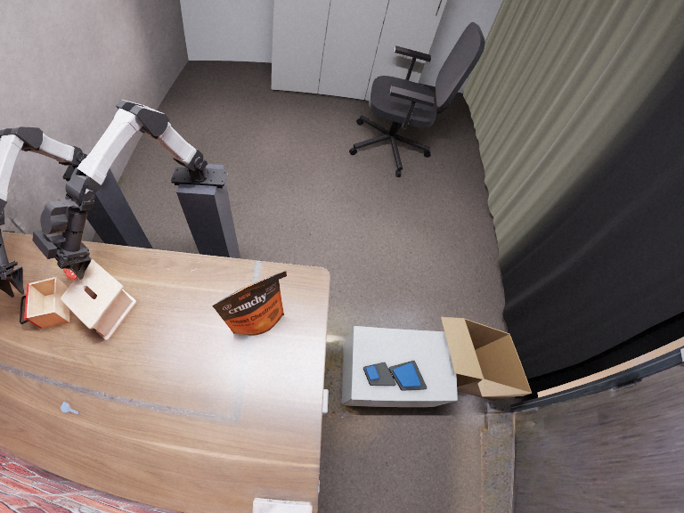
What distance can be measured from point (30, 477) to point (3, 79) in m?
1.507

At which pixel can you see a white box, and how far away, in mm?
(381,361), 1524 mm

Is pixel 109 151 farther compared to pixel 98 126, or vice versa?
pixel 98 126

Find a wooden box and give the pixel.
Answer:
[99,301]

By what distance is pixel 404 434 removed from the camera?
64.39 inches

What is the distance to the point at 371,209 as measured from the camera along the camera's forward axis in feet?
7.515

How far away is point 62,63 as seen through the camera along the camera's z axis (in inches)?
48.89

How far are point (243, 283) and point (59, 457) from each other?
770mm

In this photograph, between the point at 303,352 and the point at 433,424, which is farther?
the point at 433,424

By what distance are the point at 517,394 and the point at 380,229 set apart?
4.170 feet

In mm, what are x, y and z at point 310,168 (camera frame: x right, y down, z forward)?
(-218, -605, 2389)

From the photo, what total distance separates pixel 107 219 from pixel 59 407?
81.1 centimetres

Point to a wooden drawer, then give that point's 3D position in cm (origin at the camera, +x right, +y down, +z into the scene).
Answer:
[43, 295], at (-94.9, 12.3, 84.1)

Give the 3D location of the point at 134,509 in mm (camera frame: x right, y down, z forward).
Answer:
(-479, 584, 569)

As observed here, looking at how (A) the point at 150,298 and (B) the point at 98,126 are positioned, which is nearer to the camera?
(A) the point at 150,298

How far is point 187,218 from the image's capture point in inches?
49.20

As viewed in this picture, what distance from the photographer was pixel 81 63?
139.8 cm

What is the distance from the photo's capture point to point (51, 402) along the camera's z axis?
71.1 cm

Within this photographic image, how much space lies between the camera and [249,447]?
2.551ft

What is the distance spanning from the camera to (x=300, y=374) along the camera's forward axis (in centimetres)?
89.2
